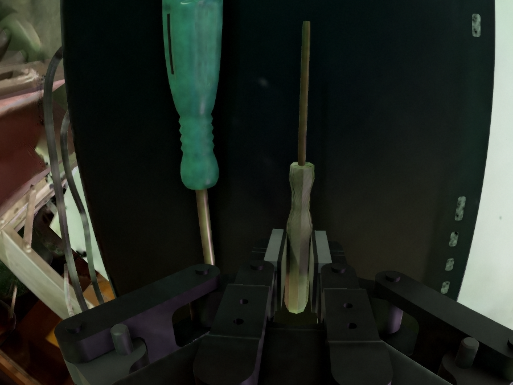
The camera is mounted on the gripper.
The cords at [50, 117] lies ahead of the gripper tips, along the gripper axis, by 0.06 m.
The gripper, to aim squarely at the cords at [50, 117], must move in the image up.
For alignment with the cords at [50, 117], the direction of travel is left.
